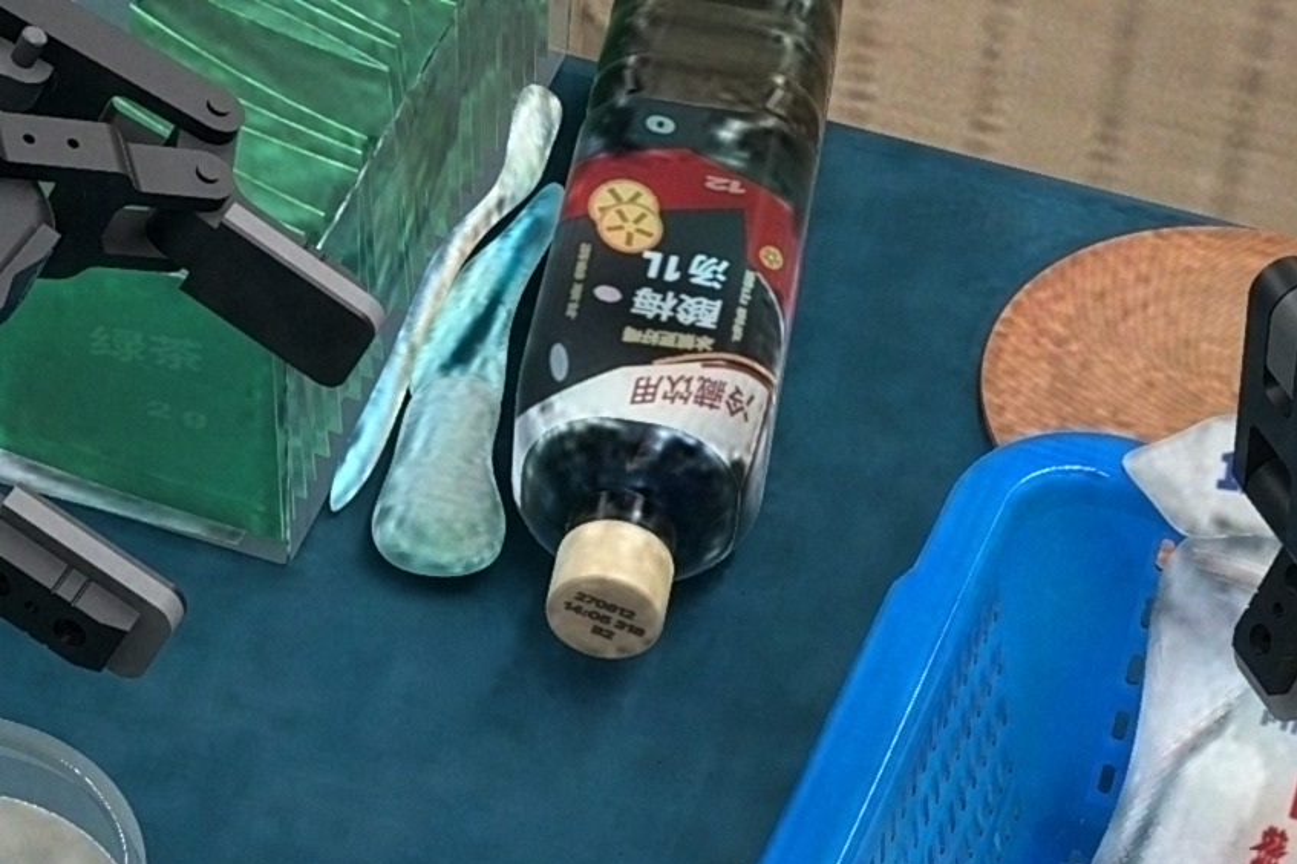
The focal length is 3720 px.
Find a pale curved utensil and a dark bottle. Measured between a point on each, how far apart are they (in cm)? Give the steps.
Pale curved utensil: pixel (538, 101), depth ≈ 112.2 cm
Dark bottle: pixel (702, 213), depth ≈ 101.1 cm
Offset in the image plane ≈ 6.8 cm
Depth offset = 112.2 − 101.1 = 11.1 cm
Distance = √(offset in the image plane² + depth offset²) = √(6.8² + 11.1²) = 13.0 cm
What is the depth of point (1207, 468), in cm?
89.3
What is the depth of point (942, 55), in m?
1.841
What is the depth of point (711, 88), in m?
1.053
